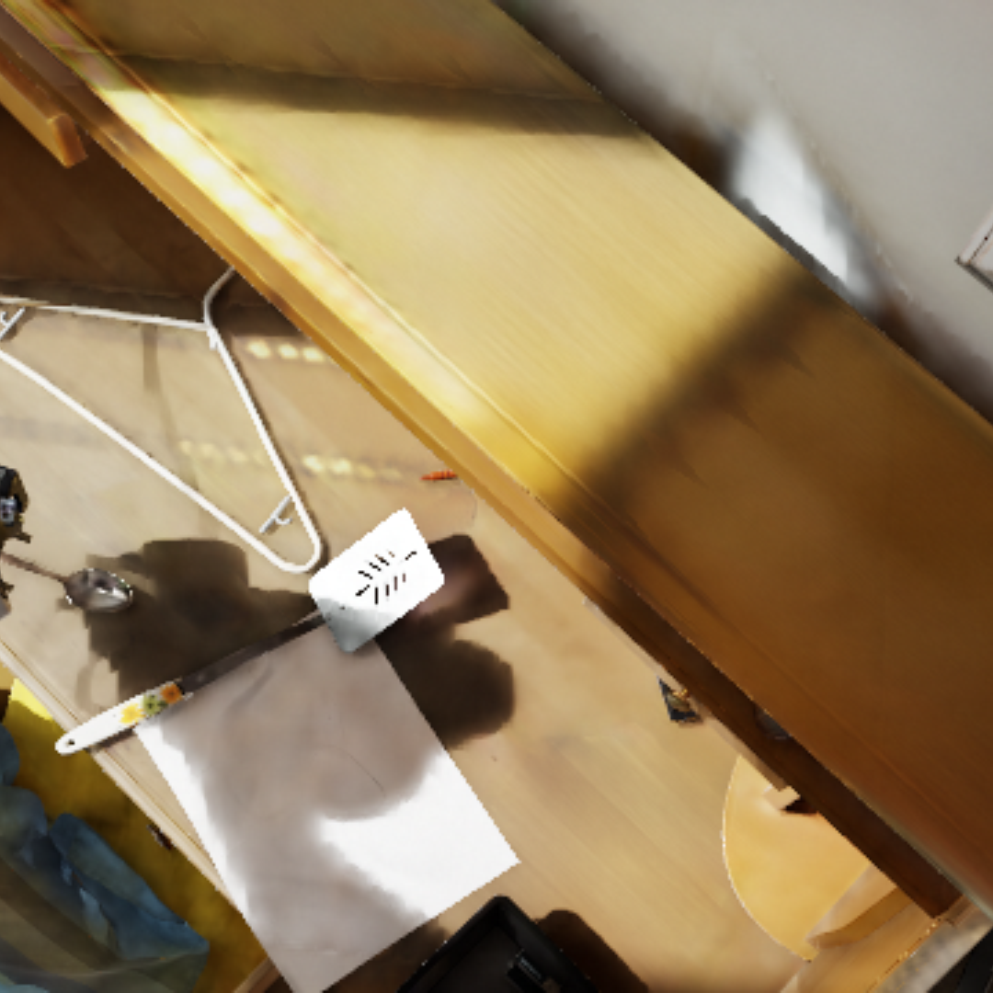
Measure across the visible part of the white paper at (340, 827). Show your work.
Actual size ~ 26.6 cm
Edge pixels: (237, 669), (408, 931)
Apparent size = sqrt((408 - 237)**2 + (931 - 669)**2) = 313 px
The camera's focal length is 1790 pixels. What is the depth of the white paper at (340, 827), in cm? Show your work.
Depth = focal length * actual size / apparent size = 1790 * 26.6 / 313 = 152.1 cm
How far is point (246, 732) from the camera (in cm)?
153.5
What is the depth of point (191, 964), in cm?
167.9
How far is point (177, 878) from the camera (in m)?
1.75
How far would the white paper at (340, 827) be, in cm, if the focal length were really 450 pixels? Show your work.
Depth = focal length * actual size / apparent size = 450 * 26.6 / 313 = 38.2 cm
